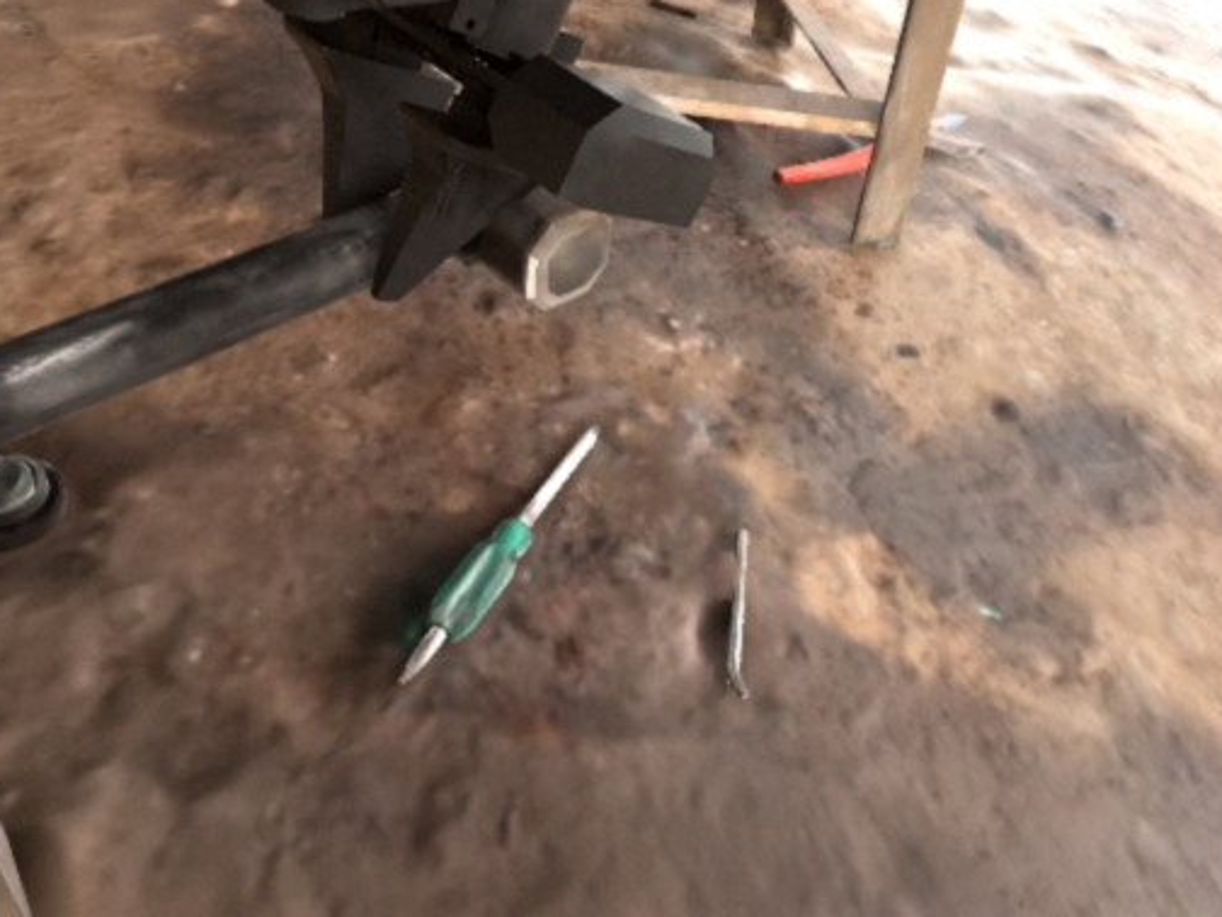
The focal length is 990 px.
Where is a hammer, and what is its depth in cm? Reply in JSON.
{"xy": [338, 251], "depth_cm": 32.4}
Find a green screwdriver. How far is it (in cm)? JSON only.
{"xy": [483, 568], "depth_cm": 38.9}
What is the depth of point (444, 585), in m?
0.385
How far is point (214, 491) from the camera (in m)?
0.407
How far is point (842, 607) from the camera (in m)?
0.445
